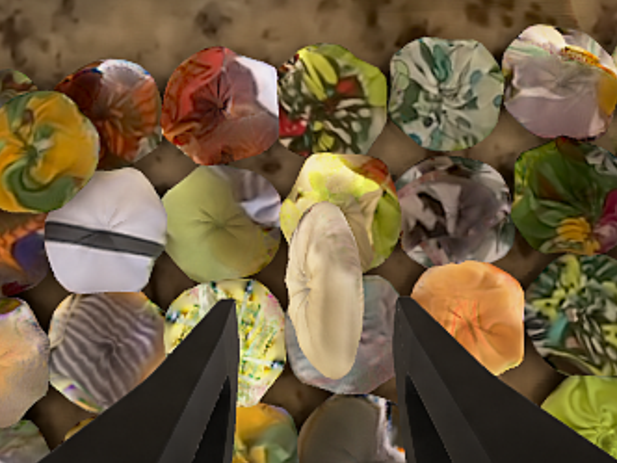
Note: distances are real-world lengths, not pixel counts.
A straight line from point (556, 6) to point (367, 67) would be 6.5 cm long.
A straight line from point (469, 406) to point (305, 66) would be 12.7 cm long.
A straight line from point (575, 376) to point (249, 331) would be 9.4 cm long.
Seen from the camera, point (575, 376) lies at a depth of 16.9 cm.
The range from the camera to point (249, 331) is 16.6 cm.
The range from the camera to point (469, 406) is 7.2 cm.
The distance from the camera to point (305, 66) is 17.4 cm.
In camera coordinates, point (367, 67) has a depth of 17.5 cm.
